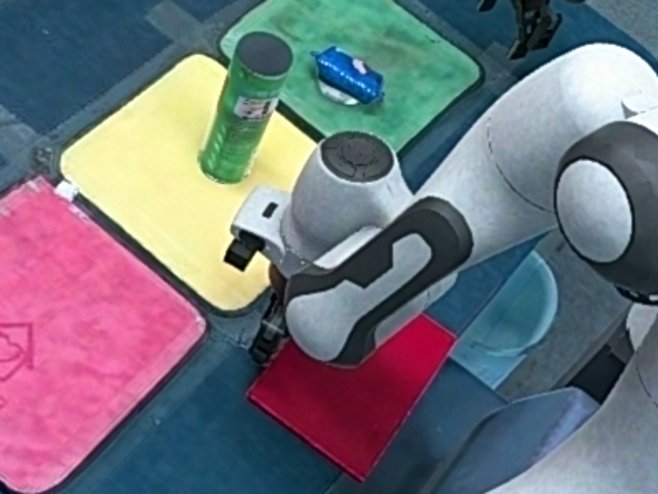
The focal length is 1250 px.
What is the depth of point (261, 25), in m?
1.69
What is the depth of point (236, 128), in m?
1.43
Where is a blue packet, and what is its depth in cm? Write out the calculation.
Position in the image: (352, 82)
Edges: (310, 53), (384, 96)
Apparent span = √((384 - 310)² + (96 - 53)²) = 86 px
Real span ≈ 11.8 cm
Distance = focal length × real span / apparent span = 1250 × 11.8 / 86 = 171.5 cm
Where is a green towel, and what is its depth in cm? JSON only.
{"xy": [360, 20], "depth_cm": 174.3}
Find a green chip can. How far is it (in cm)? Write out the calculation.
Position in the image: (267, 52)
Edges: (219, 99), (271, 117)
Apparent span = √((271 - 219)² + (117 - 99)²) = 55 px
Real span ≈ 6.3 cm
Distance = focal length × real span / apparent span = 1250 × 6.3 / 55 = 143.2 cm
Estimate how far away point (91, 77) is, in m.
1.56
